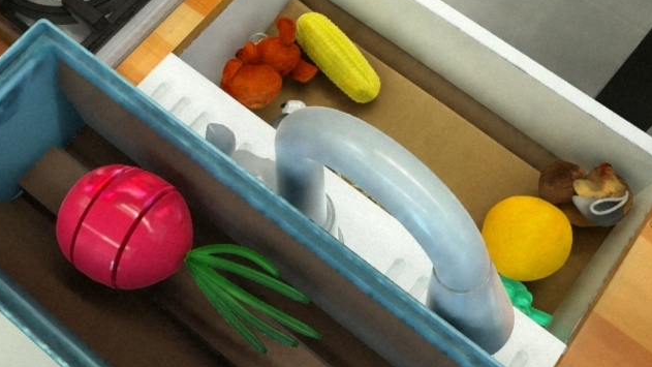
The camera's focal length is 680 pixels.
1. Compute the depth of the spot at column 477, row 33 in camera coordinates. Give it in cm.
50.1
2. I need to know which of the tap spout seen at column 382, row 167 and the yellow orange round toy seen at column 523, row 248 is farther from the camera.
yellow orange round toy
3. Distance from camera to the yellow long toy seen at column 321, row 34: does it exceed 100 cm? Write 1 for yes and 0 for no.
0
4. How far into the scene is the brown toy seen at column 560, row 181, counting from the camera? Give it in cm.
49.8
